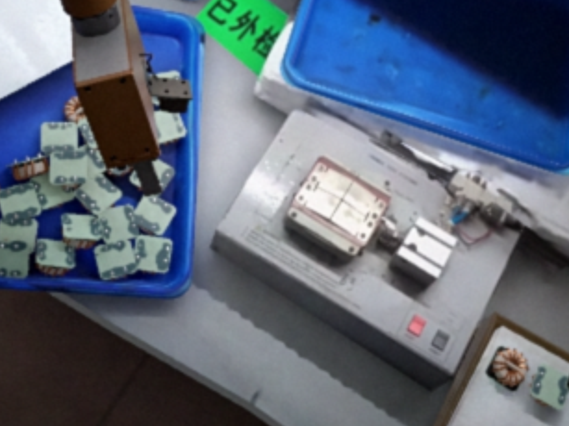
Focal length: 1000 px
(1) Could you estimate how far point (508, 50) is from the camera, in centimetres? Leave out the unit.
Solution: 112.8
(2) Give me the direct distance from the empty blue tray located at (399, 21) to the grey tester fixture located at (338, 239). [centimetres] Leave out the unit.
Solution: 29.1
(3) depth of point (232, 23)
[centimetres] Leave out the unit.
Solution: 114.0
(4) How much is the distance from point (177, 262) to point (455, 278), in centimetres? Leave out the unit.
Solution: 28.1
